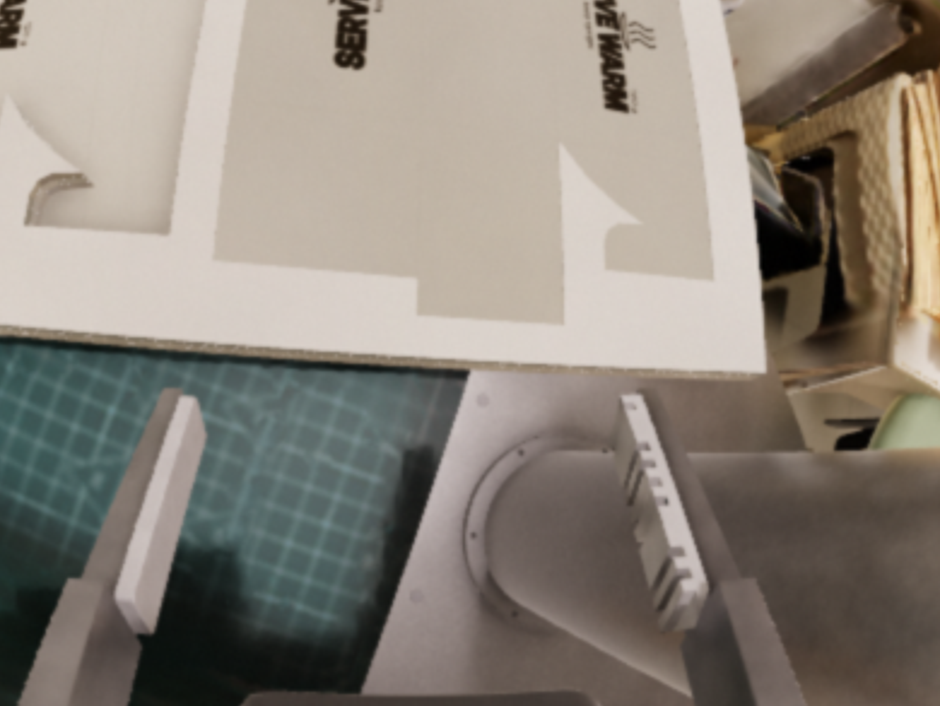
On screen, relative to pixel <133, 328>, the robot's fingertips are lower.
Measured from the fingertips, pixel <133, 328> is 11 centimeters away.
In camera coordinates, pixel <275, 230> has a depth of 21 centimeters.
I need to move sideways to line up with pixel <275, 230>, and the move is 4 centimeters to the left.
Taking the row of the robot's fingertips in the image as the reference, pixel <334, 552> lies below it.
